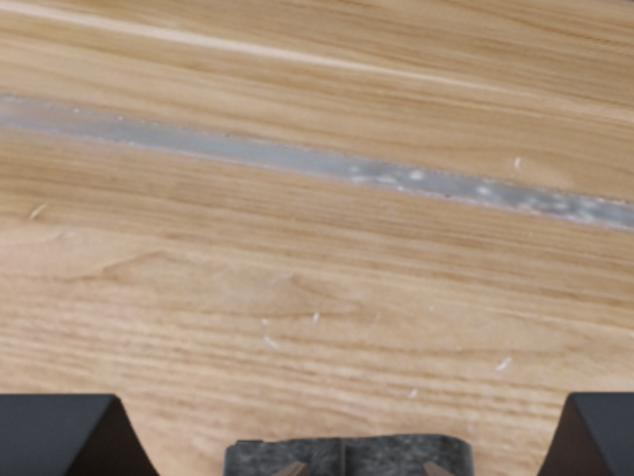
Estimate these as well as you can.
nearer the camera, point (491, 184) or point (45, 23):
Point (491, 184)
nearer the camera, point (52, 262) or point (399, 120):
Point (52, 262)
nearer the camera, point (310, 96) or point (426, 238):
Point (426, 238)
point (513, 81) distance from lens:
378 mm
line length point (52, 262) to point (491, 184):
222 mm
